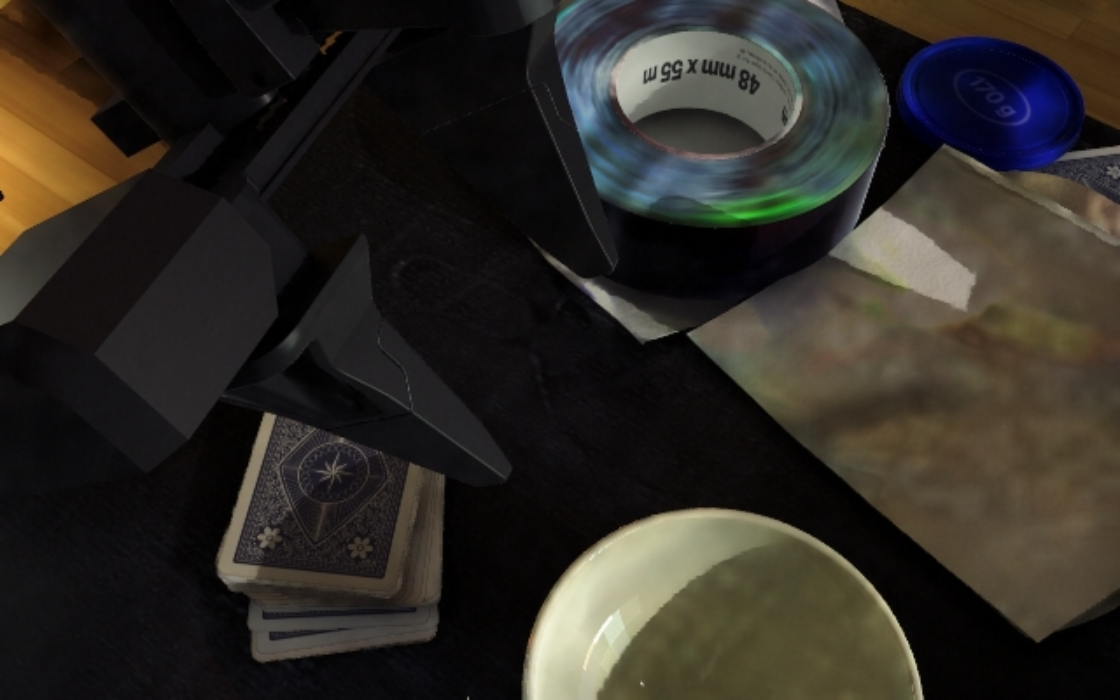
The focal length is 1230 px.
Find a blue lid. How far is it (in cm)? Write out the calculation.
Position in the image: (1000, 130)
Endpoints: (903, 72), (1079, 131)
Apparent span = √((1079 − 903)² + (131 − 72)²) = 186 px
Real span ≈ 8.4 cm
Depth = focal length × real span / apparent span = 1230 × 8.4 / 186 = 55.5 cm
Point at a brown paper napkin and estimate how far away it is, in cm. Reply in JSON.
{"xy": [961, 282], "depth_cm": 51.0}
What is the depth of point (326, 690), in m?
0.414
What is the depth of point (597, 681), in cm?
39.4
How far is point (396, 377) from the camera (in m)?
0.230
